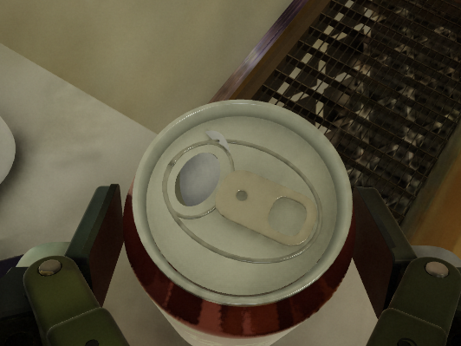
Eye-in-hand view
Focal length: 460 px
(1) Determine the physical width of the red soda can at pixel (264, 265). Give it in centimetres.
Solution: roughly 6.0 centimetres
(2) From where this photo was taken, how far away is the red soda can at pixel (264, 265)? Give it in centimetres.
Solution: roughly 10.9 centimetres
